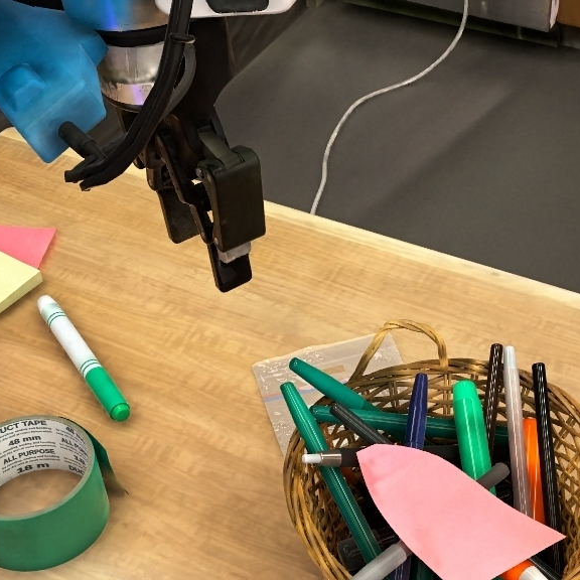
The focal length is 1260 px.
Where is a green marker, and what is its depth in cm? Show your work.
Position in the image: (462, 402)
Edges: (456, 432), (485, 427)
Apparent size = sqrt((485 - 456)^2 + (432 - 427)^2) = 29 px
True size: about 1.6 cm
Depth = focal length * true size / apparent size = 1260 * 1.6 / 29 = 69.5 cm
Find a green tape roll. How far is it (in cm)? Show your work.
Position in the image: (70, 443)
Edges: (0, 423), (72, 559)
Apparent size = sqrt((72 - 0)^2 + (559 - 423)^2) = 154 px
True size: about 9.5 cm
Depth = focal length * true size / apparent size = 1260 * 9.5 / 154 = 77.7 cm
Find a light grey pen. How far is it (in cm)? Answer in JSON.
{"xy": [511, 385], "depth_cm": 67.9}
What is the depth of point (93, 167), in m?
0.522
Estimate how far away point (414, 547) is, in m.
0.593
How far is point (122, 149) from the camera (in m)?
0.508
